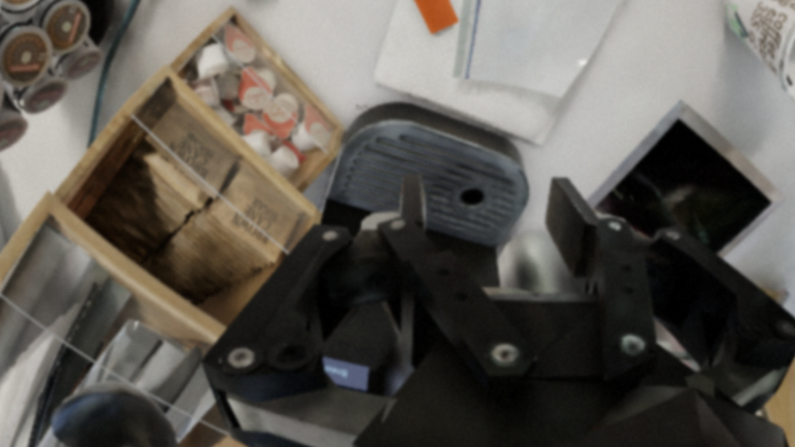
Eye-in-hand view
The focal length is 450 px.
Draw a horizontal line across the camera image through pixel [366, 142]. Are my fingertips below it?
yes
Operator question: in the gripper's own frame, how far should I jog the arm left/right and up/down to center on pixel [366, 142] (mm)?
67 to the left, then 59 down
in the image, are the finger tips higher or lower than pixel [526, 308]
higher
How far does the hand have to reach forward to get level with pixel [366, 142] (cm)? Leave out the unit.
24.2
